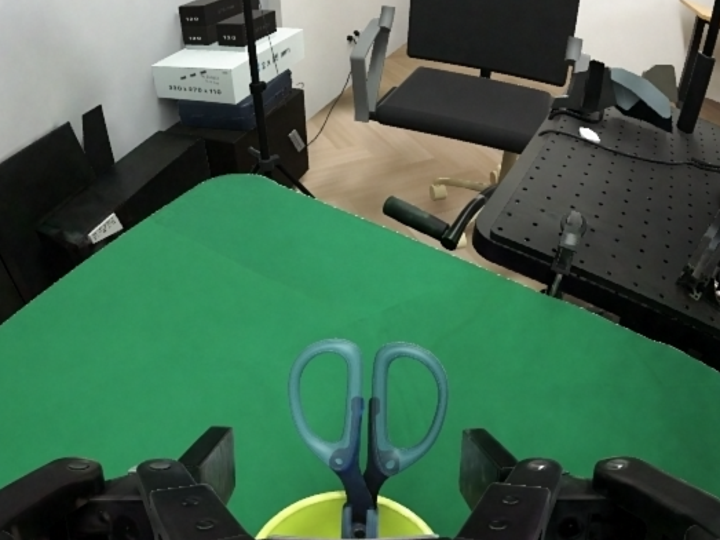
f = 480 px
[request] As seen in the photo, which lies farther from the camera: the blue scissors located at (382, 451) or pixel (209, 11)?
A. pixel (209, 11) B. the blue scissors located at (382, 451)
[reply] A
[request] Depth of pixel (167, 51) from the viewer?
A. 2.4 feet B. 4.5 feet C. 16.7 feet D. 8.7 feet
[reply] B
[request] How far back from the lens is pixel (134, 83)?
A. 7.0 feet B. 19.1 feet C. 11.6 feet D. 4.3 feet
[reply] D
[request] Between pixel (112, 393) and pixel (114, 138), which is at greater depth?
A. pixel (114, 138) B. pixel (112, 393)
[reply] A
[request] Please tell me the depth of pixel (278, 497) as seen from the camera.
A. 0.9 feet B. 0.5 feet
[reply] A
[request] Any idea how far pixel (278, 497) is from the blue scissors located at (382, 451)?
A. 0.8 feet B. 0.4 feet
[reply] B
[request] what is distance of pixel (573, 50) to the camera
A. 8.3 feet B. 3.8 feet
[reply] B
